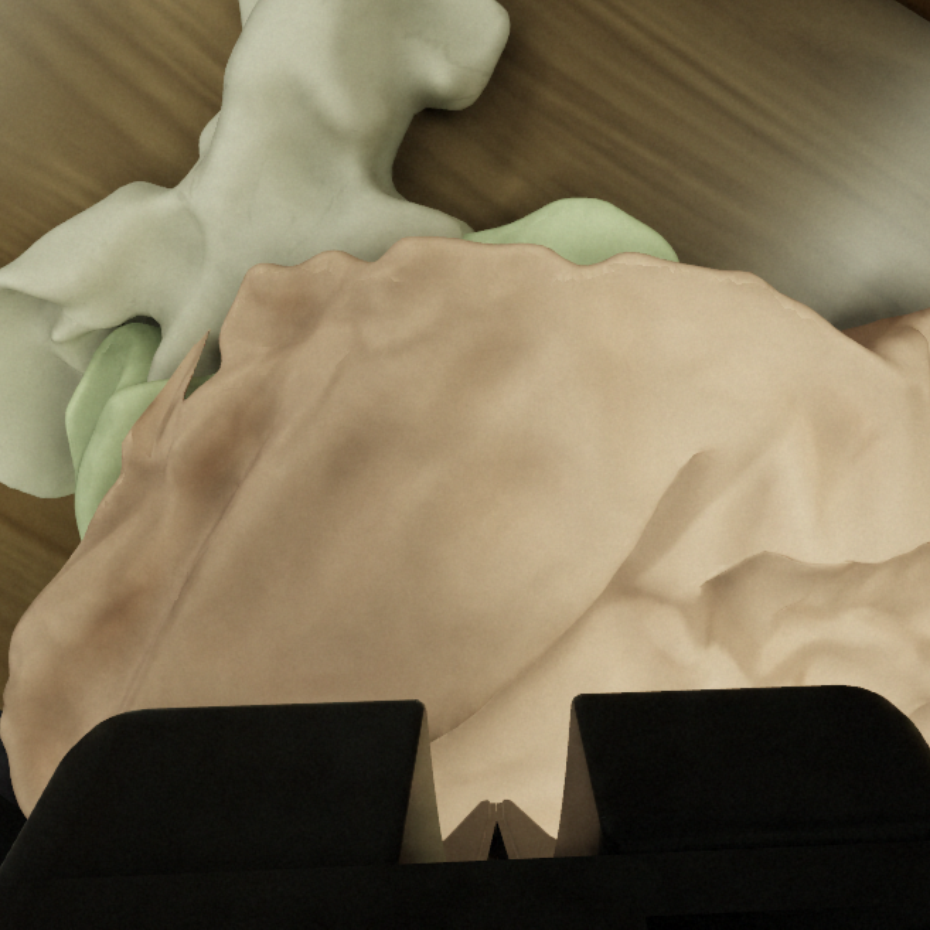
How much more forward travel do the fingers need to be level with the point at (476, 261)?
Answer: 9.3 centimetres
How much more forward travel do the fingers need to be level with the point at (644, 538)?
Answer: 7.3 centimetres
How much more forward travel do the fingers need to be level with the point at (443, 446)?
Answer: 5.6 centimetres
Sideways distance, fingertips to the point at (476, 261)?
Answer: Left by 0.2 centimetres
Is the point at (644, 538) sitting left or right of the fingertips?
Answer: Right
Verify: TCP axis passes within 2 centimetres of the point at (443, 446). Write 1 for yes and 0 for no.
Answer: 0
Is moving up or moving down in the wrist cam view what aims the gripper at the point at (476, 261)?
Answer: Up
